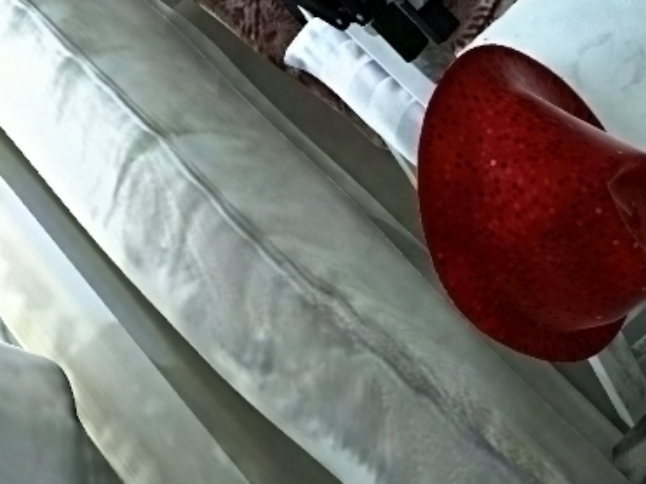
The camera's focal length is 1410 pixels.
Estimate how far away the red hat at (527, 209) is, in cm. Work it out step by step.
Real size ≈ 19.5 cm
Endpoints: (421, 124), (642, 302)
Apparent size = √((642 - 421)² + (302 - 124)²) = 284 px
Depth = focal length · real size / apparent size = 1410 · 19.5 / 284 = 96.8 cm
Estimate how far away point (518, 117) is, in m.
0.92
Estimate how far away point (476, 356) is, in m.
1.20
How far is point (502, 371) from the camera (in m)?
1.21
